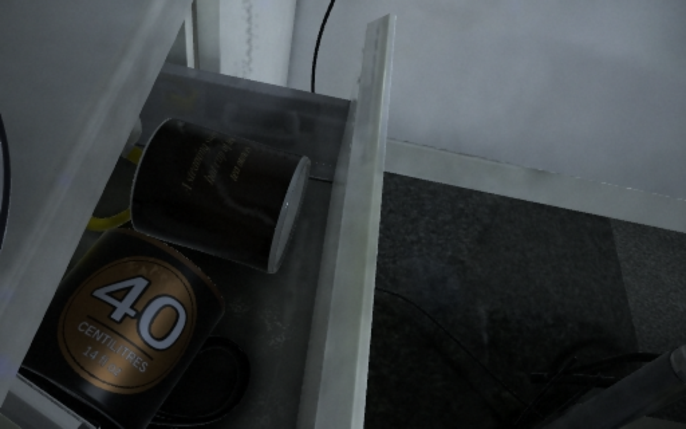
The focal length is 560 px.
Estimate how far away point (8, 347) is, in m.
0.187
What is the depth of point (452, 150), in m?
1.372
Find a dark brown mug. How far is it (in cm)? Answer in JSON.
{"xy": [207, 176], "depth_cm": 36.4}
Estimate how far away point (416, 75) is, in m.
1.204
